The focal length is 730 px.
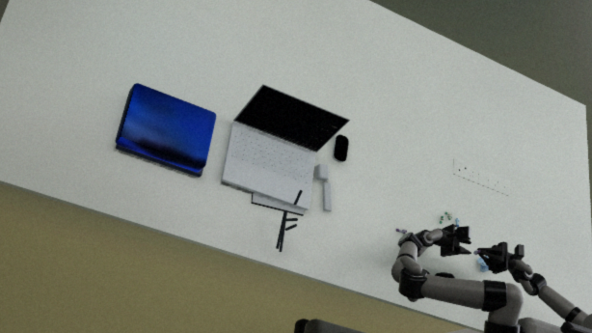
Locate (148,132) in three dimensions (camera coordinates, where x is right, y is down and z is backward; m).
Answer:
(-0.432, -0.099, -2.128)

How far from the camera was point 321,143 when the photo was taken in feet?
8.017

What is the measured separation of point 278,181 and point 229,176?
0.171 metres

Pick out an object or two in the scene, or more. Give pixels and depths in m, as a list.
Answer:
- blue rectangular box (174, 120): 2.184 m
- notepad (258, 197): 2.332 m
- laptop (309, 122): 2.354 m

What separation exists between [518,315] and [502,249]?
1.645 feet

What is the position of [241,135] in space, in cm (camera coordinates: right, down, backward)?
(-17.8, -10.1, -236.5)

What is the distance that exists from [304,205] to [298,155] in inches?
6.86

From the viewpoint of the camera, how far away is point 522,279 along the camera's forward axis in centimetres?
254.0

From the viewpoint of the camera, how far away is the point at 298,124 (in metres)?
2.369

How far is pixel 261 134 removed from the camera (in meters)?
2.406

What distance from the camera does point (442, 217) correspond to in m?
2.663

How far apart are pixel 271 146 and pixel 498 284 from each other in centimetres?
84.1

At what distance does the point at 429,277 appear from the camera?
2.091 m

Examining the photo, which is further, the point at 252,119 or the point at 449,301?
the point at 252,119

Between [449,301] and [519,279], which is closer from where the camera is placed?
[449,301]

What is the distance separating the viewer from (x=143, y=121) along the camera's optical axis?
213.2 cm

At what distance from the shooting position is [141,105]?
214.5cm

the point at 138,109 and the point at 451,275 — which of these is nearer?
the point at 138,109
